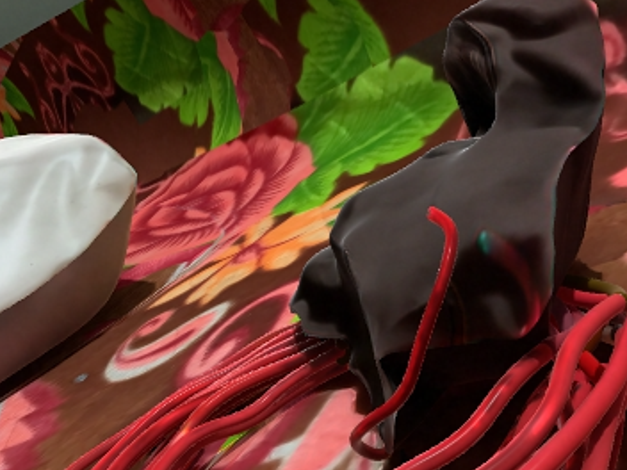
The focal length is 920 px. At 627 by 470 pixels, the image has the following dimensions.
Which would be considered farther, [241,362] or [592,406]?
[241,362]

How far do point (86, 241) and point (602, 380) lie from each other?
38.5cm

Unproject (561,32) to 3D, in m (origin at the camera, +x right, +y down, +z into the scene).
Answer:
(0.083, -0.067, 0.303)

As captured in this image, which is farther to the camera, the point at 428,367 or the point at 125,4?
the point at 125,4

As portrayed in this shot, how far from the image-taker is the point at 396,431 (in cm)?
25.9

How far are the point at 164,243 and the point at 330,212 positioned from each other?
177 millimetres

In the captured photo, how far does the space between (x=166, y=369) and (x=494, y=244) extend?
24.5 cm

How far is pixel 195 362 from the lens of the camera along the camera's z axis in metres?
0.445

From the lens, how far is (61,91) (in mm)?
1097

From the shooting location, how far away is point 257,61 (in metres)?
0.802

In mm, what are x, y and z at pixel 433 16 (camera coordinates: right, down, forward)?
(84, -152, 636)

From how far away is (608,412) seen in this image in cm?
20.4

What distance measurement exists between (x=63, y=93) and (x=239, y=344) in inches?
29.08

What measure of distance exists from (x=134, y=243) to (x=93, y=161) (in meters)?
0.176

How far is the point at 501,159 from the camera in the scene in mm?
277

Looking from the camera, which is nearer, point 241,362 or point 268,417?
point 268,417

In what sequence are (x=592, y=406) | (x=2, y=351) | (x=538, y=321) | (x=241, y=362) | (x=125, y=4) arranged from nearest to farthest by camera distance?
1. (x=592, y=406)
2. (x=538, y=321)
3. (x=241, y=362)
4. (x=2, y=351)
5. (x=125, y=4)

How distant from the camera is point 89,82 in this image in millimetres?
1038

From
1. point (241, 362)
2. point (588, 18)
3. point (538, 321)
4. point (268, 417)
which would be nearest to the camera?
point (538, 321)

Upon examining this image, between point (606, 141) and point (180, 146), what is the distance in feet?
1.764

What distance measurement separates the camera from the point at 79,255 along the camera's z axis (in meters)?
0.527

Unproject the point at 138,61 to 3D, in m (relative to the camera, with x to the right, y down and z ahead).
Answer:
(-0.178, -0.177, 0.945)

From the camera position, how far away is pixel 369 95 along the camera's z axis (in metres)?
0.696
